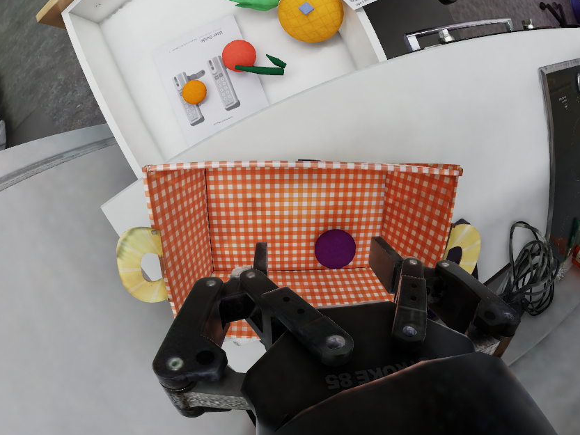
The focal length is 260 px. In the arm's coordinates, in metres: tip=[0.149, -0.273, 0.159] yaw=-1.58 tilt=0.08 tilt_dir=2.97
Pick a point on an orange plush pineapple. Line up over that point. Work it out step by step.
Orange plush pineapple: pixel (311, 7)
Where the gripper would land: (298, 192)
Offset right in the picture ~ 0.030 m
Offset up in the picture ~ 0.236 m
Picture right, in the arm's axes = (cos(yaw), sin(yaw)) = (cos(-1.58), sin(-1.58)) = (-0.009, -1.000)
Picture up, in the arm's axes = (-sin(yaw), cos(yaw)) = (1.000, -0.009)
Move = offset right * picture right + offset up * picture up = 0.030 * (-0.009, -1.000) + 0.236 * (1.000, -0.009) = (0.236, -0.032) m
Goal = tip + move = (0.149, -0.273) + (0.236, -0.032) = (0.385, -0.305) m
Distance to move = sqrt(0.236**2 + (-0.032)**2) = 0.238 m
Lined up before the move (within 0.02 m)? 0.238 >= 0.02, so no
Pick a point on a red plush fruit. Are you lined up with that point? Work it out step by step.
Red plush fruit: pixel (232, 53)
Where the gripper would land: (298, 192)
Offset right in the picture ~ -0.080 m
Offset up in the picture ~ 0.178 m
Picture right, in the arm's axes = (cos(yaw), sin(yaw)) = (cos(-1.58), sin(-1.58)) = (-0.009, -1.000)
Picture up, in the arm's axes = (-sin(yaw), cos(yaw)) = (1.000, -0.009)
Move = offset right * picture right + offset up * picture up = -0.080 * (-0.009, -1.000) + 0.178 * (1.000, -0.009) = (0.179, 0.078) m
Goal = tip + move = (0.149, -0.273) + (0.179, 0.078) = (0.328, -0.195) m
Distance to move = sqrt(0.179**2 + 0.078**2) = 0.195 m
Lined up (within 0.02 m)? 0.195 >= 0.02, so no
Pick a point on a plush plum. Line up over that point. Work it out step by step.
Plush plum: pixel (328, 247)
Where the gripper would land: (298, 192)
Offset right in the picture ~ 0.030 m
Offset up in the picture ~ -0.054 m
Picture right, in the arm's axes = (cos(yaw), sin(yaw)) = (cos(-1.58), sin(-1.58)) = (-0.009, -1.000)
Picture up, in the arm's axes = (-sin(yaw), cos(yaw)) = (1.000, -0.009)
Move = offset right * picture right + offset up * picture up = 0.030 * (-0.009, -1.000) + (-0.054) * (1.000, -0.009) = (-0.054, -0.030) m
Goal = tip + move = (0.149, -0.273) + (-0.054, -0.030) = (0.095, -0.303) m
Distance to move = sqrt((-0.054)**2 + (-0.030)**2) = 0.062 m
Lined up before the move (within 0.02 m)? 0.062 >= 0.02, so no
